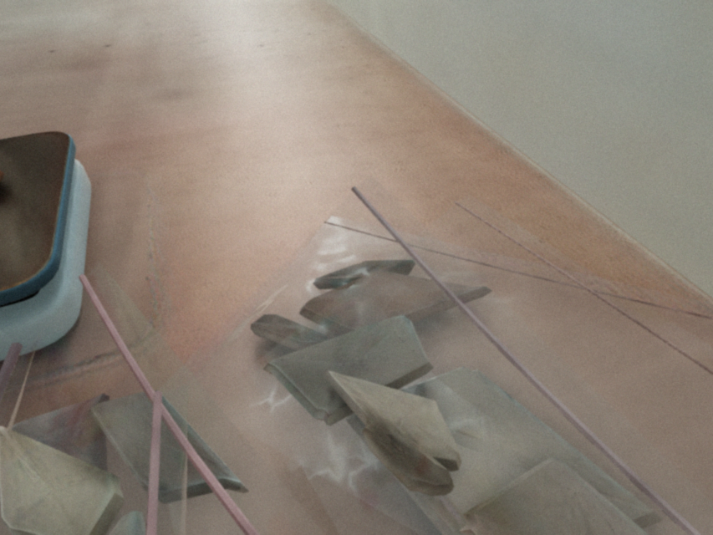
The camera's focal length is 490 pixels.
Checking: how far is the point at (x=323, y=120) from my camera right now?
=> 32.8 cm
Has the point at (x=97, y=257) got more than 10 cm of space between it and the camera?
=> Yes
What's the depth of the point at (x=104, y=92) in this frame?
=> 37.1 cm
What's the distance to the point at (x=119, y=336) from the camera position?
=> 12.5 cm
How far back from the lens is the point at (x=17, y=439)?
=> 11.4 cm
